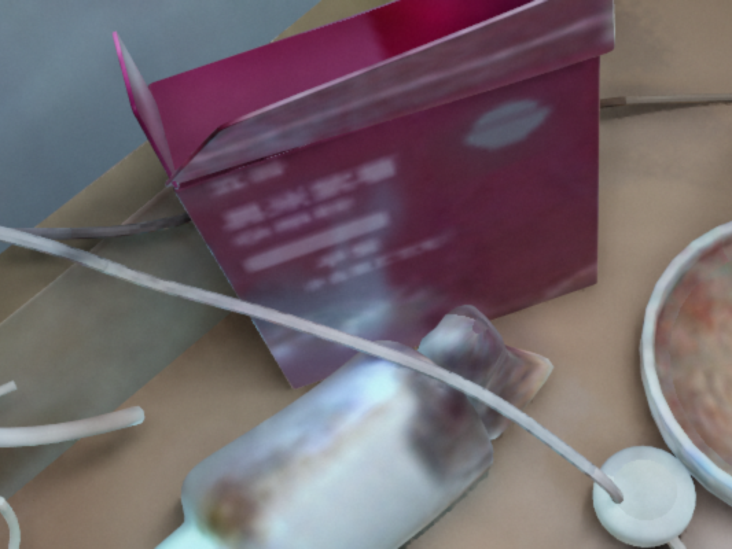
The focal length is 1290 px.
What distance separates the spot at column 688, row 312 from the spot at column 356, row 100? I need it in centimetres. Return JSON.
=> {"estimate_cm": 16.0}
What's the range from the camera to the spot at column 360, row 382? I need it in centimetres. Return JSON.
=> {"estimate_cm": 34.5}
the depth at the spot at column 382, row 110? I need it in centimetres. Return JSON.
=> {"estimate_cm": 28.1}
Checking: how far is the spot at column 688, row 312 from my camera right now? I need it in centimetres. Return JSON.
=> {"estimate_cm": 38.5}
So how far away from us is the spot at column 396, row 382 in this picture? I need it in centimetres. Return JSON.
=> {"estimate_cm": 34.2}
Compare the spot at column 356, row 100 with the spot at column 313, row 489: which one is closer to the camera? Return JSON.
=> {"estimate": "spot at column 356, row 100"}
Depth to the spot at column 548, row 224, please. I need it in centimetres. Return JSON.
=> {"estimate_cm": 35.8}
